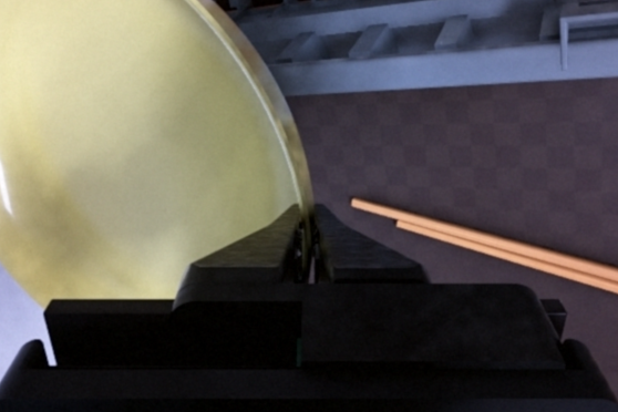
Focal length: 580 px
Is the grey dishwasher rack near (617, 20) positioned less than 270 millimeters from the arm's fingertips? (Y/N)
Y
